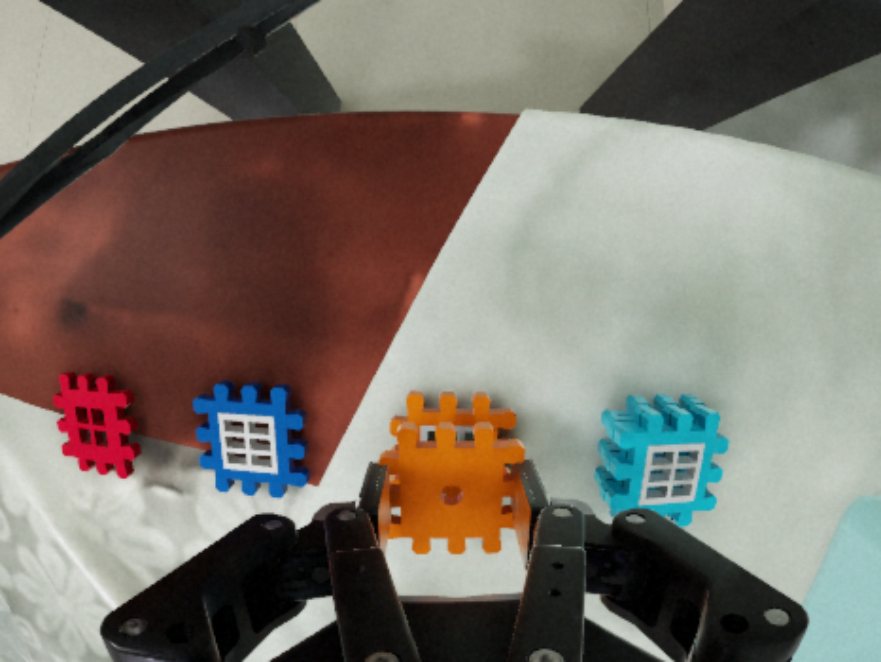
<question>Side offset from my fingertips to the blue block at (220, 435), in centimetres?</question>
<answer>left by 9.4 centimetres</answer>
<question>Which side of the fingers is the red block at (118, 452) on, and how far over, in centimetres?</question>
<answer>left by 15.1 centimetres</answer>
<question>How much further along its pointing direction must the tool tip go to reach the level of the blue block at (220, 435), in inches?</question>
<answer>0.9 inches</answer>
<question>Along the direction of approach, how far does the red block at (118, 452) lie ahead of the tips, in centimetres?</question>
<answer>2.2 centimetres</answer>
